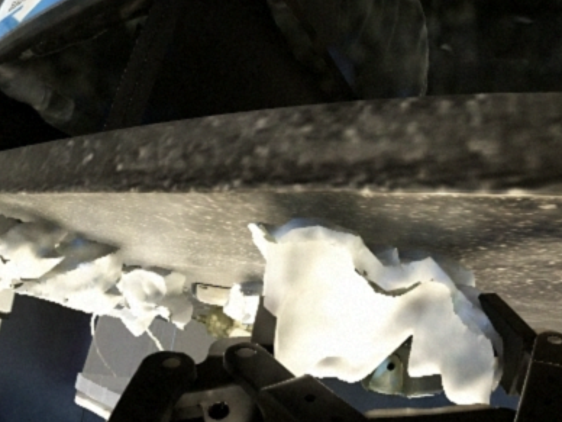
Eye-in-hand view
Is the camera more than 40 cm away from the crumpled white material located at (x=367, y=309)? no
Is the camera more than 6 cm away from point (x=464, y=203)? yes
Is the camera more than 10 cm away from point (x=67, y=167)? yes
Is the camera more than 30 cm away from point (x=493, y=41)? yes
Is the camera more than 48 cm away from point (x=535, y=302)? no
